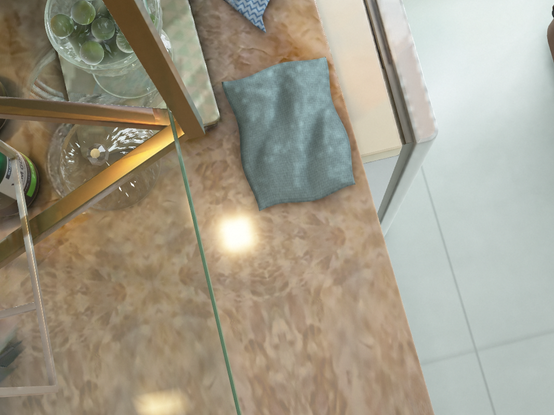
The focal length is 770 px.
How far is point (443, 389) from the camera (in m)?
1.595
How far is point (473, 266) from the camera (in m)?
1.637
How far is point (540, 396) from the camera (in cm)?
157.8
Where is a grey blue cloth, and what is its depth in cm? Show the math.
Position in the image: (317, 159)
Opposite edges: (273, 65), (307, 201)
Span in pixels = √((307 - 273)² + (201 - 65)²) = 140 px
True span ≈ 15.2 cm
Depth = focal length × true span / span in pixels = 770 × 15.2 / 140 = 83.6 cm
